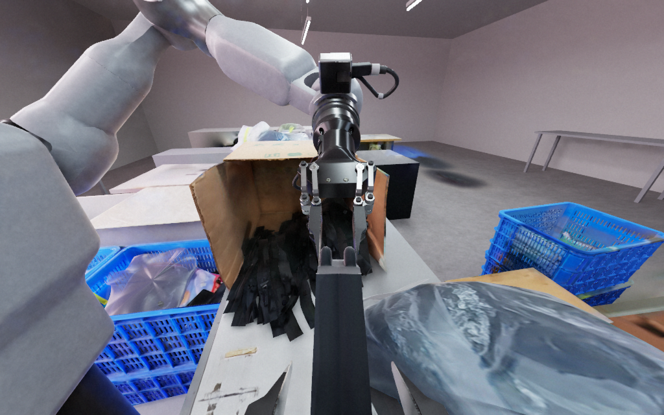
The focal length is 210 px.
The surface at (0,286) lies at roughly 0.230 m from the camera.
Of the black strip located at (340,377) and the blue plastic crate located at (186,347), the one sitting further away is the blue plastic crate.
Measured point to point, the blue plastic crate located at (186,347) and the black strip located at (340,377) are 0.914 m apart.
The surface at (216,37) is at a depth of 0.339 m.
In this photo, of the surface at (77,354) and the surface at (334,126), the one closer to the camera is the surface at (334,126).
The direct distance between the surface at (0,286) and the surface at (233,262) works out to 0.380 m.
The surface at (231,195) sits 0.616 m from the camera.
